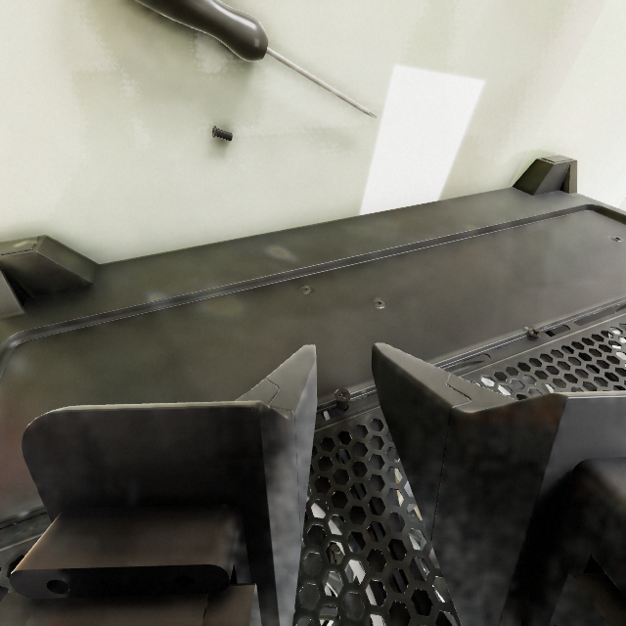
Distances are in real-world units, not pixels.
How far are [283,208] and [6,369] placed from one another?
0.171m

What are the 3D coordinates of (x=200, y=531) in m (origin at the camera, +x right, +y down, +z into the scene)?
(-0.013, 0.026, 0.036)

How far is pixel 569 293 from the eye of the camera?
171mm

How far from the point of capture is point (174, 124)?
0.159m

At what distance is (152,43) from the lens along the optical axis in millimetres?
137

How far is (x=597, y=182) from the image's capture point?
0.316 m

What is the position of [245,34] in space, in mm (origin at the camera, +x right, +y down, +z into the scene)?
(-30, -124, 134)

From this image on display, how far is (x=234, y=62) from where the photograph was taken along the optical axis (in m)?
0.152

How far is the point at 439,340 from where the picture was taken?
5.73 inches

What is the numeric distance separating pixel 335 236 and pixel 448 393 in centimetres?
16.5

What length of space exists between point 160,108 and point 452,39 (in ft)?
0.571

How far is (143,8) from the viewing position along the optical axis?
0.425 ft

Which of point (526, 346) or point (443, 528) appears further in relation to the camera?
point (526, 346)

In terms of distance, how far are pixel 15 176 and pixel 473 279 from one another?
252 millimetres

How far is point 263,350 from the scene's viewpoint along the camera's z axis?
0.142 meters

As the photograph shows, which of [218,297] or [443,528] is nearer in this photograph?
[443,528]
